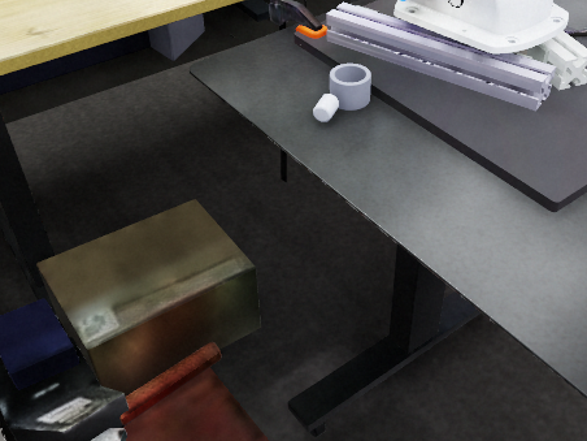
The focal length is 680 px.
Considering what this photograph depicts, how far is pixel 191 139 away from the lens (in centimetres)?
197.7

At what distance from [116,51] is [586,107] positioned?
1820 mm

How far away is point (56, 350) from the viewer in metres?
1.262

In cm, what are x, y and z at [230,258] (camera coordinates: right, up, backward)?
(-12.6, -7.5, -137.1)

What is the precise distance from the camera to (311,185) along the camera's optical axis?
5.968 feet

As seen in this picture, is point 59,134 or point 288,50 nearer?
point 288,50

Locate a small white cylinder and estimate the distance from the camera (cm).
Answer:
(325, 112), 80.5 cm

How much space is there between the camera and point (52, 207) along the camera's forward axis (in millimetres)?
1778

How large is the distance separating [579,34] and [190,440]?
37.69 inches

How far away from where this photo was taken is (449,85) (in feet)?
2.765

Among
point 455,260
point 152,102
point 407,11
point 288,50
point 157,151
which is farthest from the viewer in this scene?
point 152,102

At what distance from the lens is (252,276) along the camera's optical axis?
4.460 feet

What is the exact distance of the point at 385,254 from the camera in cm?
162.9

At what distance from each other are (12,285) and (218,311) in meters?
0.546

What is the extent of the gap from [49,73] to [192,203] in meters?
1.013

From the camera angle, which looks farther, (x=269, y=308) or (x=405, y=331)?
(x=269, y=308)

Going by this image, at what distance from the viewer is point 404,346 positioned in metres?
1.318

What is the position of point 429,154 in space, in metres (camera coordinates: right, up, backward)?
(0.153, 0.075, -0.768)
